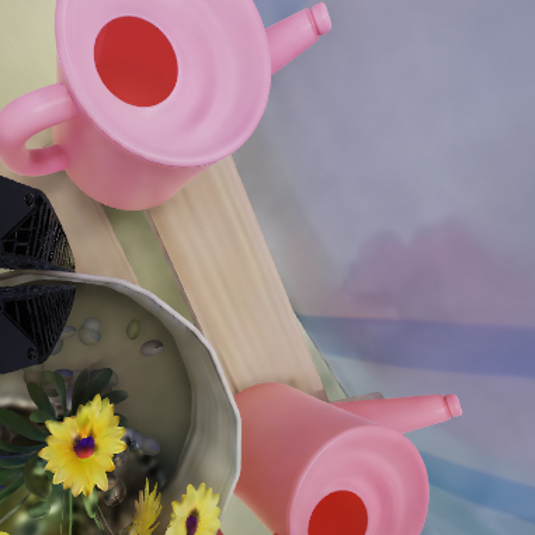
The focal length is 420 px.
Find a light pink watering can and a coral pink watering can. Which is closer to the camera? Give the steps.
Light pink watering can: at (156, 54), depth ≈ 26.3 cm
Coral pink watering can: at (318, 466), depth ≈ 22.4 cm
Compare the depths: 22.4 < 26.3
Closer to the camera: coral pink watering can
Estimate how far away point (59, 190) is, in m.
0.363
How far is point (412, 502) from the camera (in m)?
0.249
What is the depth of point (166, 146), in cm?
18.4
